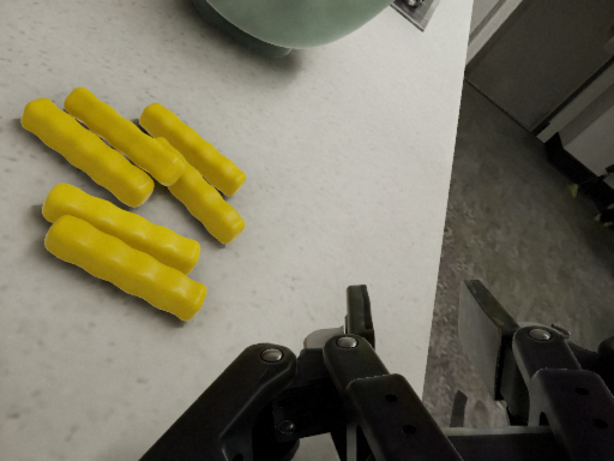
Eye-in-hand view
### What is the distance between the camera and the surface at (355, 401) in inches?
3.9 inches

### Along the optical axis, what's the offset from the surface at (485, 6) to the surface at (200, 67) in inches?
-50.5 inches

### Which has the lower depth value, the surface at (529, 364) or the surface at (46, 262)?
the surface at (529, 364)

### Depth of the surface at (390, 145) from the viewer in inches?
14.2 inches

